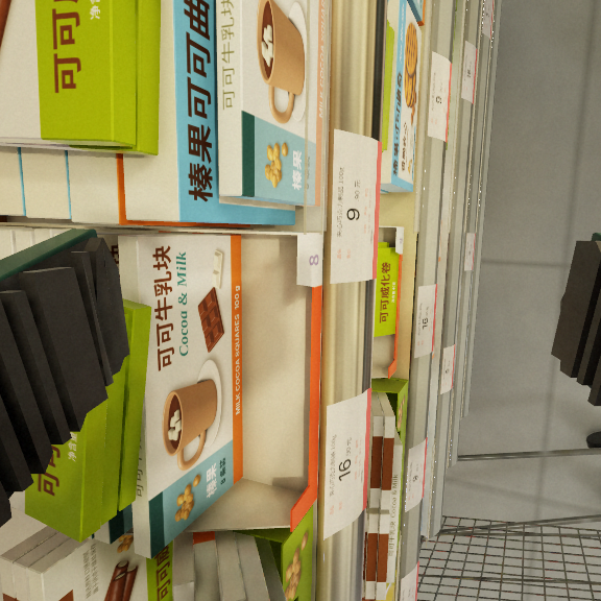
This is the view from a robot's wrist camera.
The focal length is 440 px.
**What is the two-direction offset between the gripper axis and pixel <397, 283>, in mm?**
Right 62 millimetres and down 159 millimetres

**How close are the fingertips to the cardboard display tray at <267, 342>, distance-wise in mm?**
Approximately 202 millimetres

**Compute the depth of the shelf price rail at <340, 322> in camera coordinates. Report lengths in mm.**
Approximately 264 millimetres

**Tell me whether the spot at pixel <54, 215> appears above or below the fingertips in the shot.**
Above

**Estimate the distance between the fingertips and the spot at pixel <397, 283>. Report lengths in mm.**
Approximately 431 millimetres

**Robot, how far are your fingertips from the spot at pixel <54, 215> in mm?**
Approximately 171 millimetres

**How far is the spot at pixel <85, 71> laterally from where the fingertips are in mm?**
Left 87 millimetres

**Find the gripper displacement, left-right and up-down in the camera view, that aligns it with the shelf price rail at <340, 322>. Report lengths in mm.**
Left 2 millimetres and down 88 millimetres

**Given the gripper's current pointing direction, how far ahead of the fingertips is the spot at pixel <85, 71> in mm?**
Approximately 95 millimetres

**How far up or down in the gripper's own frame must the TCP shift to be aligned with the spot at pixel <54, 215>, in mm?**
Down 13 millimetres

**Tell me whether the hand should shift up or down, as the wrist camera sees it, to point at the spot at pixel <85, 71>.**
Up

